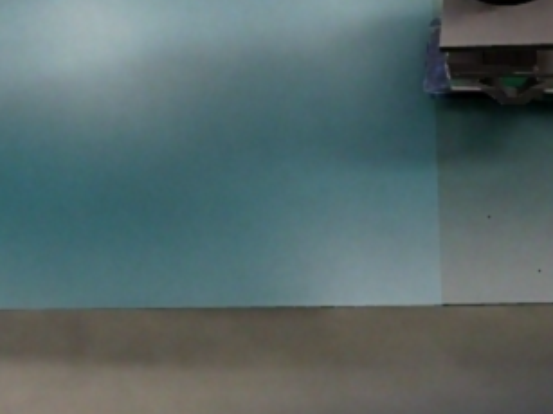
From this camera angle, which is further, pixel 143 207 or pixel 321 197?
pixel 143 207

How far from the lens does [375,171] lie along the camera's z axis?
1.605 ft

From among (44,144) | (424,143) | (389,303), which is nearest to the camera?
(389,303)

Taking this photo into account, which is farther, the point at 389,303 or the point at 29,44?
the point at 29,44

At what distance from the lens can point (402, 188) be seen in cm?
48.0

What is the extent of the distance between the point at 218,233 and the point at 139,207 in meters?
0.063

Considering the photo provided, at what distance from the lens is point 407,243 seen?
467mm

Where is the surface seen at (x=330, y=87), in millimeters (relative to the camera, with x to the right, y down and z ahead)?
(37, -82, 520)

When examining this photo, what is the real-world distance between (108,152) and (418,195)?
224 mm

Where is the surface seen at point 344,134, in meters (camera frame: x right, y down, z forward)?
(0.045, -0.048, 0.504)

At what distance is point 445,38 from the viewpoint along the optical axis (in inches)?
15.08

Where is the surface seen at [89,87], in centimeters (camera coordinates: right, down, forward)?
(-14.2, -9.1, 57.6)

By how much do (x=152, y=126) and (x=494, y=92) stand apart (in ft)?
0.783

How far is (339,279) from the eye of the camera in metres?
0.471

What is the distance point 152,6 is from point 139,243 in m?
0.194

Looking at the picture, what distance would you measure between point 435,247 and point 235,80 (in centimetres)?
18.7

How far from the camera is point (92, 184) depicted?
544 mm

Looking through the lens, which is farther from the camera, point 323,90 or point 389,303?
point 323,90

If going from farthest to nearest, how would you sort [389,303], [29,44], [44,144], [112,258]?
[29,44]
[44,144]
[112,258]
[389,303]

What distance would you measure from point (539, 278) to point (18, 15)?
0.451 metres

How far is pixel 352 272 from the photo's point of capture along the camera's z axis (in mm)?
470

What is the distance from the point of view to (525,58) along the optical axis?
391 mm

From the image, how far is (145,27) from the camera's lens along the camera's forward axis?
58.2 cm
